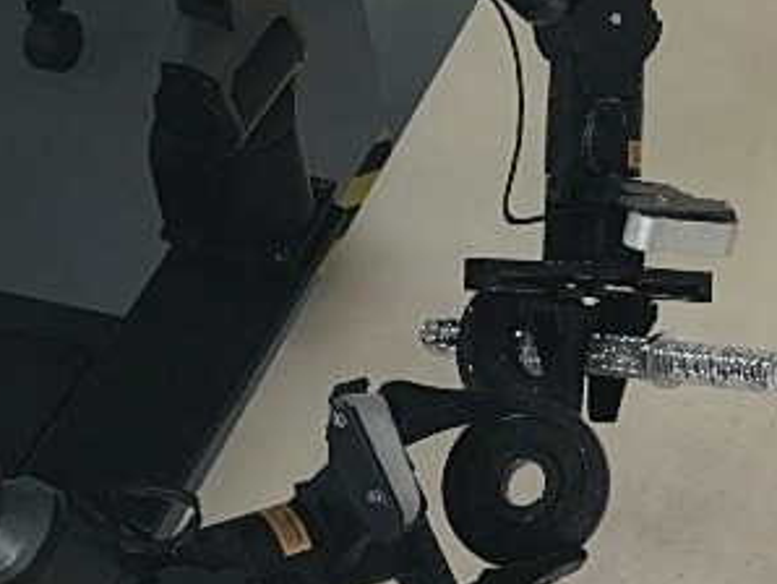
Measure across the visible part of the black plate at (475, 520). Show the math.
Physical size ≈ 9.5 cm
Edge pixels: (443, 503), (607, 455)
Apparent size = sqrt((607 - 443)^2 + (503 - 455)^2) = 171 px
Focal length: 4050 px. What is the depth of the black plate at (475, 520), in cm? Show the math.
Distance = focal length * physical size / apparent size = 4050 * 9.5 / 171 = 225.0 cm
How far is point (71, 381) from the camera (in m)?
2.598
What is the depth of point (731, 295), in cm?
263.2
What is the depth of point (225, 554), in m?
2.106
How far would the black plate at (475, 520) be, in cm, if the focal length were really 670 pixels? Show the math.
Distance = focal length * physical size / apparent size = 670 * 9.5 / 171 = 37.2 cm
